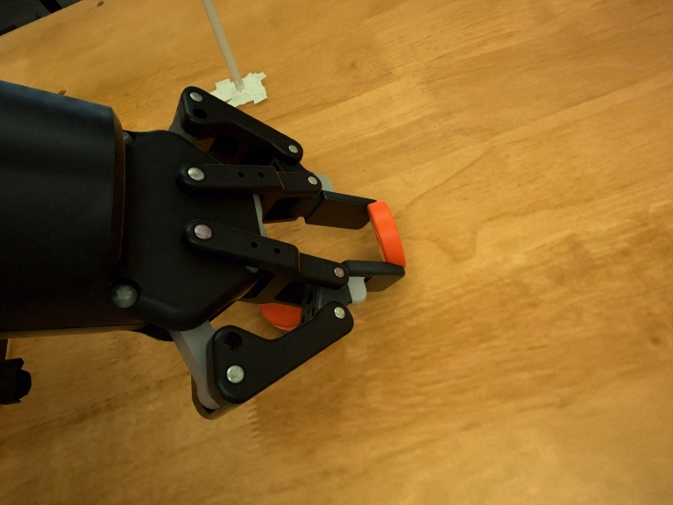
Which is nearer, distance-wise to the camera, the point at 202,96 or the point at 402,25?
the point at 202,96

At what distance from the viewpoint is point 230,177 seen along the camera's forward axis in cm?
14.5

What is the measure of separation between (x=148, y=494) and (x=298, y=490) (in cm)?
8.0

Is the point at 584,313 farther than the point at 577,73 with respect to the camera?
No

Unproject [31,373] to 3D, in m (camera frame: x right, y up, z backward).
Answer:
(-0.192, -0.076, -0.238)

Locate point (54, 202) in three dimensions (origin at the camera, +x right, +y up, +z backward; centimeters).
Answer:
(-6.8, 1.2, -9.1)

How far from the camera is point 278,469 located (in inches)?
7.29

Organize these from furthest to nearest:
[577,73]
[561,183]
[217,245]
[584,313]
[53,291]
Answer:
1. [577,73]
2. [561,183]
3. [584,313]
4. [217,245]
5. [53,291]

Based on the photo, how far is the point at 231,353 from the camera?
0.11 m

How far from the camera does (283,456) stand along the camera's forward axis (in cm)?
18.7

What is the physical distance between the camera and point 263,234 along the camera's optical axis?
0.492ft

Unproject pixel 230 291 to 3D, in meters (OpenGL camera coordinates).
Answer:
(-0.036, -0.013, -0.130)

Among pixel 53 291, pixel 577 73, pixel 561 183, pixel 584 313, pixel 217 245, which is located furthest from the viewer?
pixel 577 73

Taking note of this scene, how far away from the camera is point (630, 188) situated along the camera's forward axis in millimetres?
206

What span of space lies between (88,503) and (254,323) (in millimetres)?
124

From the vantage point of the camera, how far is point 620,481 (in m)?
0.16

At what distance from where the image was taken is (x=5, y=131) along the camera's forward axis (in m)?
0.09

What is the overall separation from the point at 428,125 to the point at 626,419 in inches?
7.53

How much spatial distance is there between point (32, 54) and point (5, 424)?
1.239 ft

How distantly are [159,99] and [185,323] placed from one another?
27.7 cm

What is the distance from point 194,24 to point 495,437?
41.0cm

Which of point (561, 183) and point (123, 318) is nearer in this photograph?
point (123, 318)

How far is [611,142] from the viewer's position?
0.22 m
